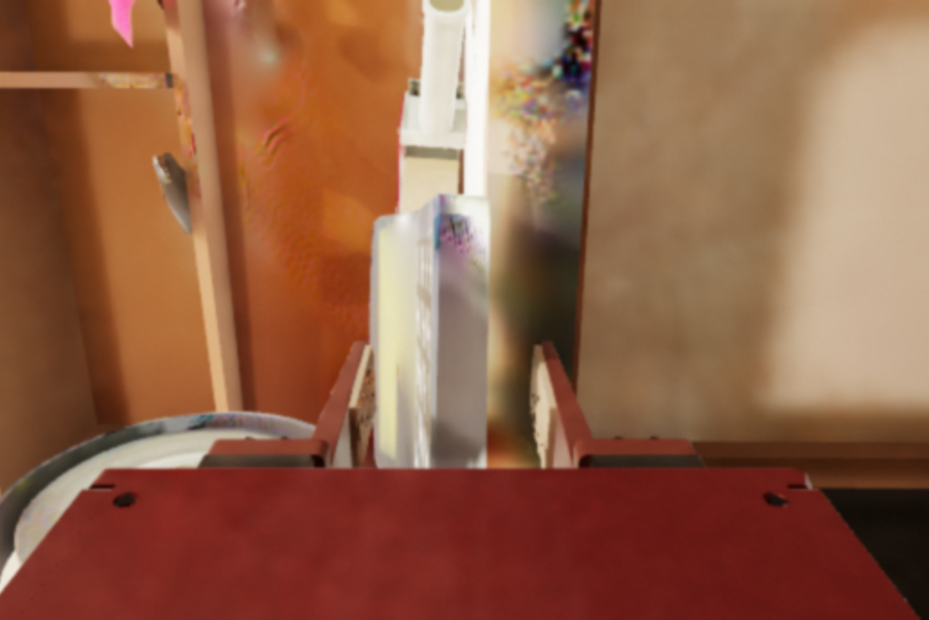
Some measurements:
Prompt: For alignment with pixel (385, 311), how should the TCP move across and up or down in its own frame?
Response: Left: 32 mm, down: 21 mm.

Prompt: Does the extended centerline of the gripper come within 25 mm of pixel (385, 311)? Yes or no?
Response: No.

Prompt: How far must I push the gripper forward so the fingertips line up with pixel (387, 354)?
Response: 97 mm.

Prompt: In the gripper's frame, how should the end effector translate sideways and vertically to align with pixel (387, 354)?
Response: Left: 31 mm, down: 40 mm.

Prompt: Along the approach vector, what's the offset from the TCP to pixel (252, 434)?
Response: 172 mm.

